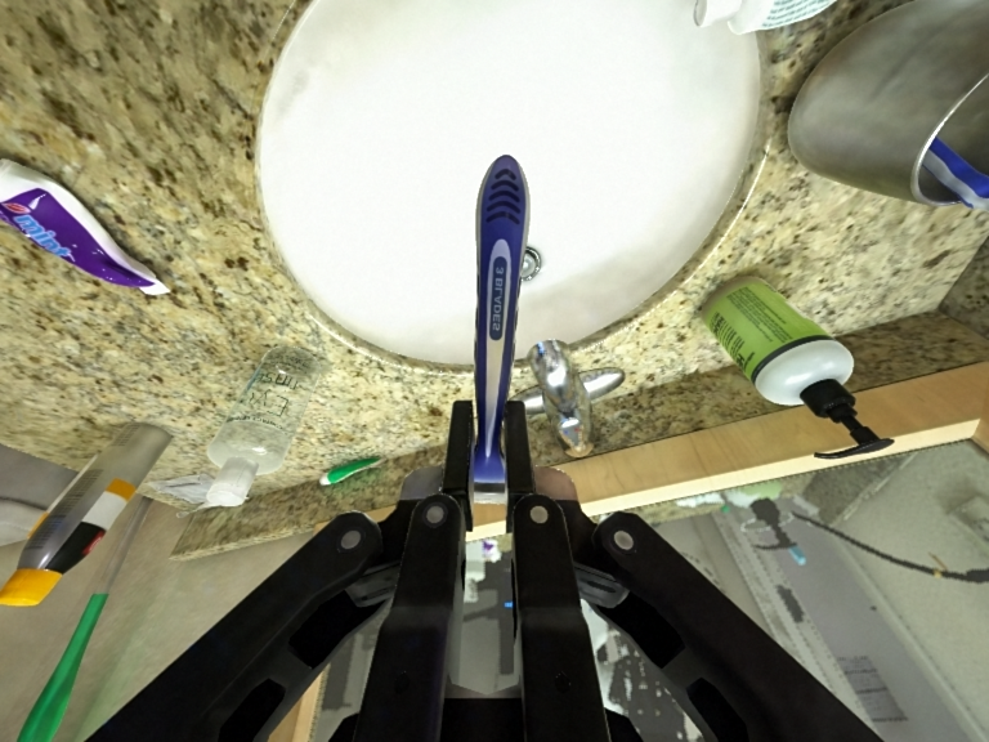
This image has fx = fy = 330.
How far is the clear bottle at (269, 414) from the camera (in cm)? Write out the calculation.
Actual size ≈ 12.4 cm
Edge pixels: (244, 457), (307, 351)
Apparent size = sqrt((307 - 244)^2 + (457 - 351)^2) = 123 px
Distance from the camera = focal length * actual size / apparent size = 330 * 12.4 / 123 = 33.3 cm
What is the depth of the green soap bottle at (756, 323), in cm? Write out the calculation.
Actual size ≈ 12.3 cm
Edge pixels: (719, 287), (815, 382)
Apparent size = sqrt((815 - 719)^2 + (382 - 287)^2) = 135 px
Distance from the camera = focal length * actual size / apparent size = 330 * 12.3 / 135 = 30.1 cm
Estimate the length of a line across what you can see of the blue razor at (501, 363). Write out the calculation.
Actual size ≈ 12.4 cm
Edge pixels: (500, 503), (503, 154)
Apparent size = sqrt((503 - 500)^2 + (503 - 154)^2) = 349 px
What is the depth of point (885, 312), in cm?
39.0
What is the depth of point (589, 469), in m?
0.413
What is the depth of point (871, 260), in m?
0.339
